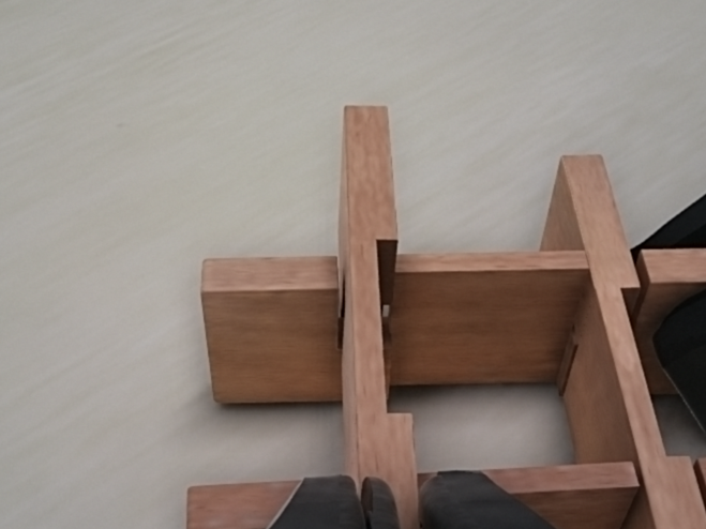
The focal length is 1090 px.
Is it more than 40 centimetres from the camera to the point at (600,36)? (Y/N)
N

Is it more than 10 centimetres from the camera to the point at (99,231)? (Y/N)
Y

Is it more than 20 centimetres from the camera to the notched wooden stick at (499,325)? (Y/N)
N

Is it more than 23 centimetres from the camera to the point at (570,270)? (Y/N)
N

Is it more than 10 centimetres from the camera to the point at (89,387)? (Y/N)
Y

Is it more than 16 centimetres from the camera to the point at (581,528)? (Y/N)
N

